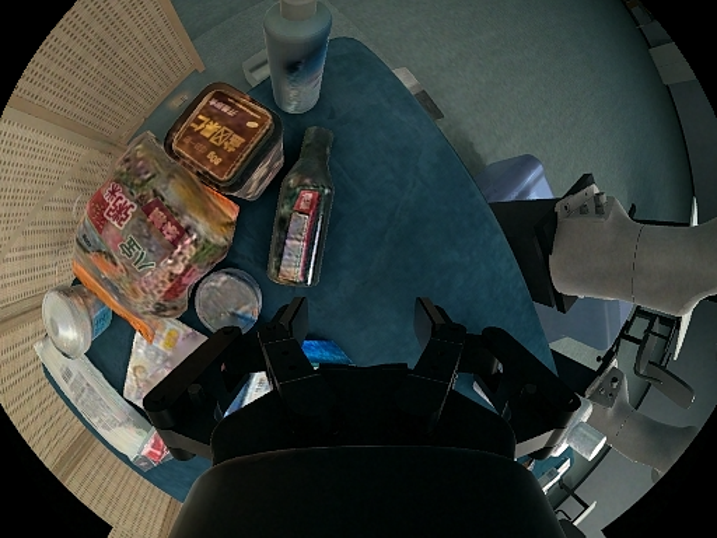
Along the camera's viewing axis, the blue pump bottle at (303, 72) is 16.4 centimetres out.
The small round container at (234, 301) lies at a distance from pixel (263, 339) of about 15.7 centimetres.
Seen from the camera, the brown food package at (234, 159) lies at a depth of 13.8 centimetres.
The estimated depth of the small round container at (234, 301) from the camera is 23.5 centimetres.
